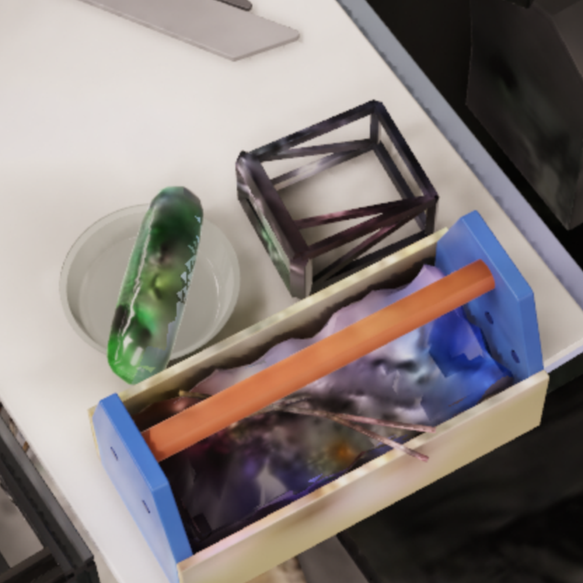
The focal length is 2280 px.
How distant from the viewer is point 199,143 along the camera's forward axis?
1.47 m

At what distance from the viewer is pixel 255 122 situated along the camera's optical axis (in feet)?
4.86

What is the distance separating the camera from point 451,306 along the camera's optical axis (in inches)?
50.71

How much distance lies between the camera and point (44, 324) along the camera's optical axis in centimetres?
141.5

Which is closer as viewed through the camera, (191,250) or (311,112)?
(191,250)

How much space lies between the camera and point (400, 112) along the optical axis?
1.48 metres

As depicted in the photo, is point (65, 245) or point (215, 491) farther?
point (65, 245)

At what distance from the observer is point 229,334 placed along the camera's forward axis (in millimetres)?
1410

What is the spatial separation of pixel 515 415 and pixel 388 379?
0.08 metres

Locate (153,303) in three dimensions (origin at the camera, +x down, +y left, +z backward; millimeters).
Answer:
(7, 82, -1358)

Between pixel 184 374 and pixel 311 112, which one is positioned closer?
pixel 184 374

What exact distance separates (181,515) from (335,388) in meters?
0.12

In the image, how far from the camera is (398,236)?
56.70 inches

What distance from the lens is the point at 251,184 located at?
139.7cm

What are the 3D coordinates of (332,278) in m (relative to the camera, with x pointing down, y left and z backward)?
(-0.008, -0.026, -1.415)

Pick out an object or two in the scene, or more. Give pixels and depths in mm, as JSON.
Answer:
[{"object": "tool box", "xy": [325, 414], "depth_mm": 1306}]

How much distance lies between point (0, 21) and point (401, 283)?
0.34 m

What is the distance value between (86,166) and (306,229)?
14.9 cm
